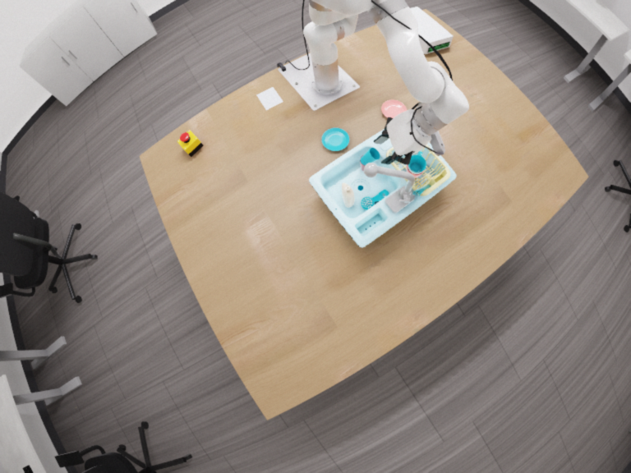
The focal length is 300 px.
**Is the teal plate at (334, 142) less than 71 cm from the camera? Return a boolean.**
false

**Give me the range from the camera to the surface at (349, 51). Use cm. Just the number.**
113.9

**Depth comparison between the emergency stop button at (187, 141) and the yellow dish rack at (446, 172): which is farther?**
emergency stop button

